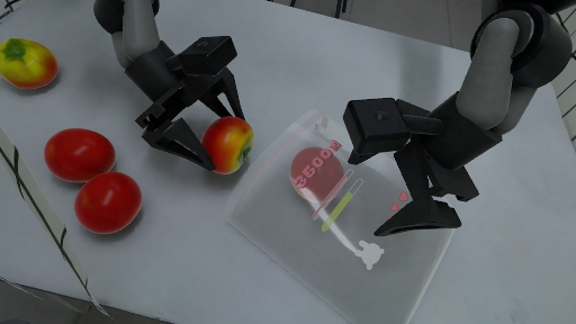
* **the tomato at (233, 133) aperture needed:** 6.2 centimetres
